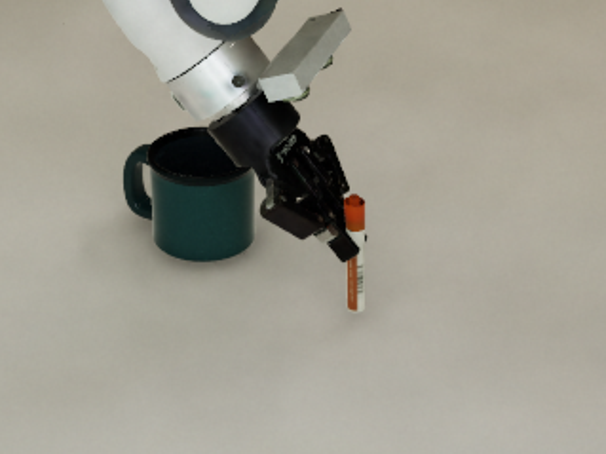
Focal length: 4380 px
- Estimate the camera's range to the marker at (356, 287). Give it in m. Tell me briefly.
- Maybe 4.1 meters.
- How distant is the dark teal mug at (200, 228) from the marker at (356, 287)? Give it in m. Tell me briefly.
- The distance is about 0.2 meters.
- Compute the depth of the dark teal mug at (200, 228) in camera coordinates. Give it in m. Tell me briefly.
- Around 4.2 meters.
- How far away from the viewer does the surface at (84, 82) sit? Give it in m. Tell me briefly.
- About 4.5 meters.
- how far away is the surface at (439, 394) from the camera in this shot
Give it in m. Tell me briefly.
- The surface at (439, 394) sits about 4.0 meters away.
